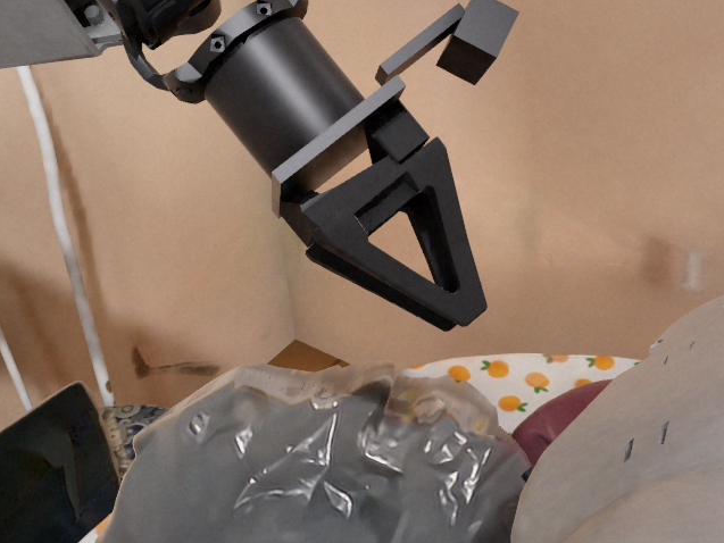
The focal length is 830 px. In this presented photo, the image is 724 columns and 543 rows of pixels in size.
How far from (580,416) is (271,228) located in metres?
1.531

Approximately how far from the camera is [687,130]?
3.679ft

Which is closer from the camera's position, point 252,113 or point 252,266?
point 252,113

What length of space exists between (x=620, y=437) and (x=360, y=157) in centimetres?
134.4

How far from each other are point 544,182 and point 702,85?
0.292m

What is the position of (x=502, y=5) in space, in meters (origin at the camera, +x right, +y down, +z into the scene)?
(0.063, -0.120, 0.375)

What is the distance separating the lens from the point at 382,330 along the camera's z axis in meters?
1.744

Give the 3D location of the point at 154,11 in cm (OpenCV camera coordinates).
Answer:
(-9.1, -11.4, 36.5)

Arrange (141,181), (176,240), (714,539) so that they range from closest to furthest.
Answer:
(714,539), (141,181), (176,240)

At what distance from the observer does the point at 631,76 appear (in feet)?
3.707

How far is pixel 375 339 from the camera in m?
1.775

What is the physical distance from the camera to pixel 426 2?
4.150 feet

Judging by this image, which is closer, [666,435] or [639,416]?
[666,435]

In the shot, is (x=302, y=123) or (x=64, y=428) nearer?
(x=302, y=123)

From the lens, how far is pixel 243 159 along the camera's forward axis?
1.619 metres

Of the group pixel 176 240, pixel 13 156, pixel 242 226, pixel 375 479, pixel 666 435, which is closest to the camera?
pixel 666 435

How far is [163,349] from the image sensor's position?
160.0cm

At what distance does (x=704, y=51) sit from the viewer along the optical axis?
3.460 ft

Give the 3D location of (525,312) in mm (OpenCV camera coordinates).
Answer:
(289, 73, 1473)

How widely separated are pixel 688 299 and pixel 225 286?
0.885 m

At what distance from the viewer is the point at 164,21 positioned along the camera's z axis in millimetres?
369

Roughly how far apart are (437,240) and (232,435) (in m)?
0.238

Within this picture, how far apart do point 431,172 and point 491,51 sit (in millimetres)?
66
